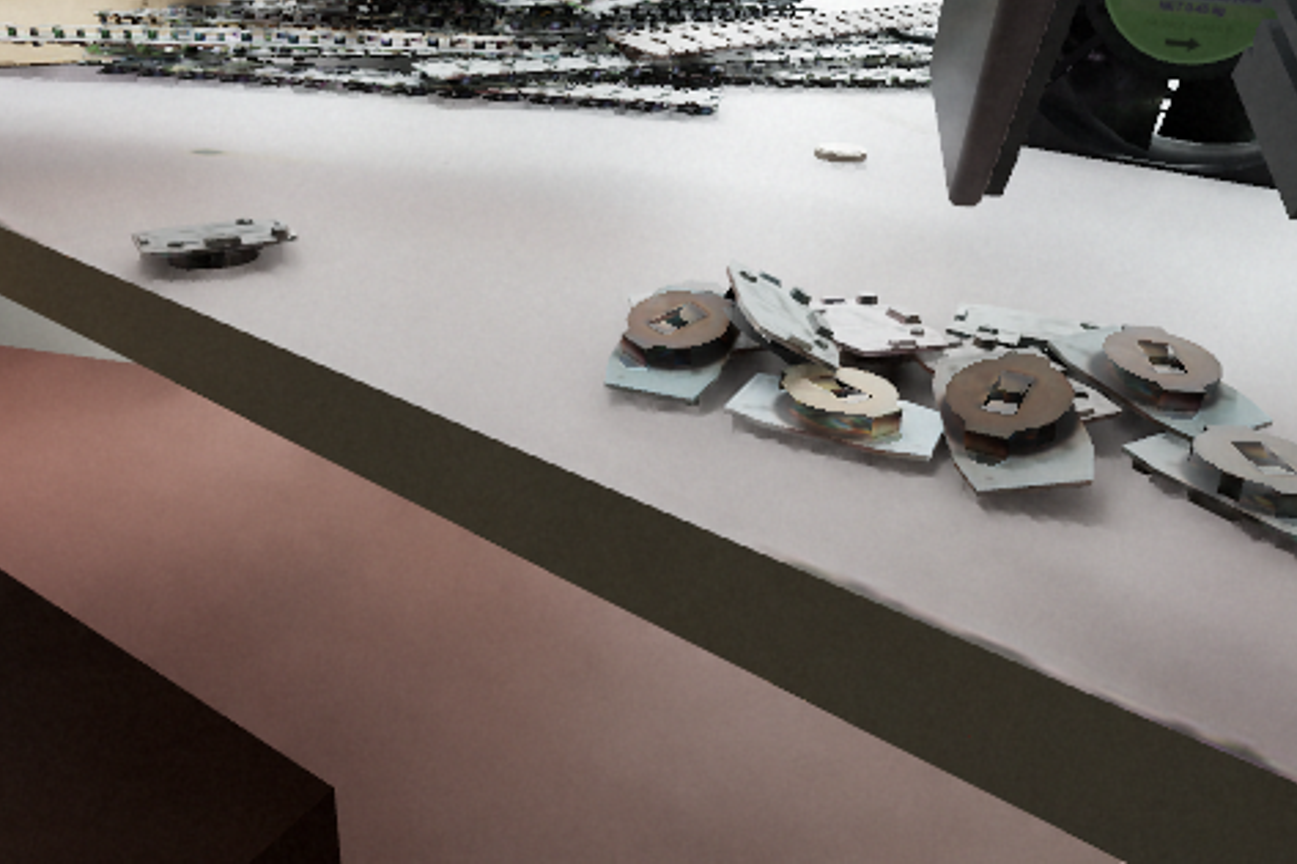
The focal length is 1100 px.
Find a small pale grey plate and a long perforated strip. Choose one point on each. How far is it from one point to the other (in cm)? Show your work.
Small pale grey plate: at (204, 237), depth: about 22.5 cm
Long perforated strip: at (382, 80), depth: about 41.3 cm
Gap across the image: about 8.2 cm
Depth gap = 41.3 - 22.5 = 18.8 cm
Distance = sqrt(gap across the image^2 + depth gap^2) = sqrt(8.2^2 + 18.8^2) = 20.5 cm
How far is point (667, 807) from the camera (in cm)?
107.8
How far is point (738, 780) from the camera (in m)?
1.115
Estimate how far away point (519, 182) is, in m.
0.298
